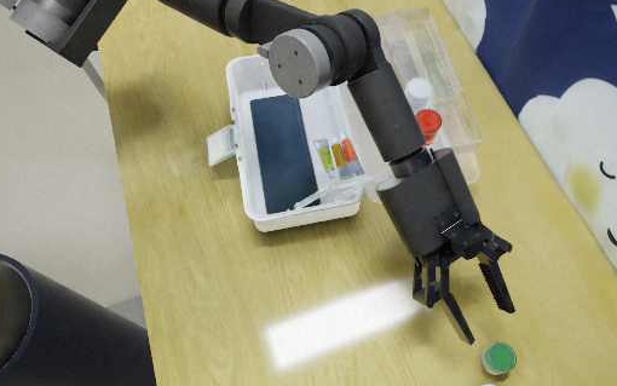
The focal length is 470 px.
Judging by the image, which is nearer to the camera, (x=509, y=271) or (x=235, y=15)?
(x=235, y=15)

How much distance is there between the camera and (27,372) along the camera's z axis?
0.58 meters

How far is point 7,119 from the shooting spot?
1.69 meters

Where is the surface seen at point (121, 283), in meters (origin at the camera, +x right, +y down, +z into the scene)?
(-0.542, 0.264, 1.402)

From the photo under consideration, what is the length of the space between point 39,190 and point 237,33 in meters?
1.36

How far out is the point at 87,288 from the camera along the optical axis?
1.40m

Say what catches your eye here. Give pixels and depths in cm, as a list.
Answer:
- yellow-green paint tube (321, 147): 61.6 cm

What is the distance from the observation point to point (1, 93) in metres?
1.74

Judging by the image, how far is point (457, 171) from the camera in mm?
474

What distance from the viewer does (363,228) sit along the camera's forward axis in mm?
648

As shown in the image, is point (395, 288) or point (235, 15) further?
point (395, 288)

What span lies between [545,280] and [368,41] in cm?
39.9

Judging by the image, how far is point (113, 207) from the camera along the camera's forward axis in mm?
1516

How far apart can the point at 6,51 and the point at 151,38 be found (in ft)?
4.44

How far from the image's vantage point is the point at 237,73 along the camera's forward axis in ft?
2.37

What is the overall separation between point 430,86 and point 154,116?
428mm

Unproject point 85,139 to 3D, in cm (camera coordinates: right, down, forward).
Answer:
(-75.3, -18.0, 163.7)

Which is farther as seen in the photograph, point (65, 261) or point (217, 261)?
point (65, 261)
